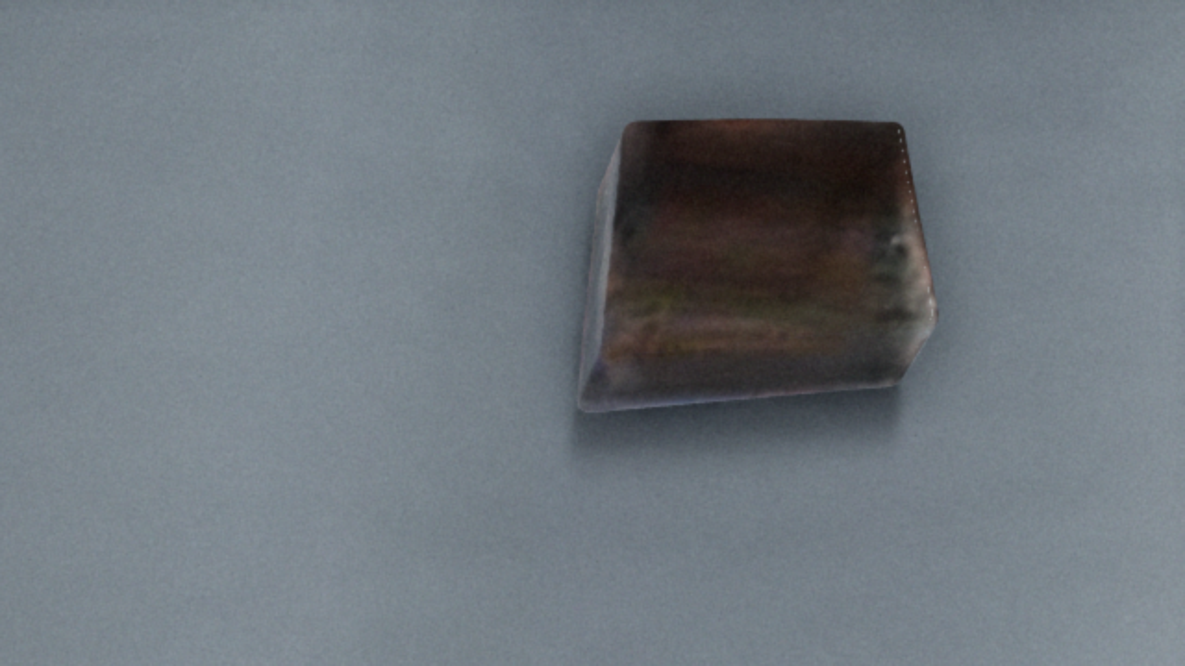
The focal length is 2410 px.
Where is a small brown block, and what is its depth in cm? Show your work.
Pixel: (748, 226)
Opposite edges: (590, 267), (927, 257)
Span in pixels = √((927 - 590)² + (267 - 257)²) = 337 px
True span ≈ 5.2 cm
Depth = focal length × true span / span in pixels = 2410 × 5.2 / 337 = 37.2 cm
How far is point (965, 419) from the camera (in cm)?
36.9
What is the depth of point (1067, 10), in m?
0.410
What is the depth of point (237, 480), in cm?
36.9
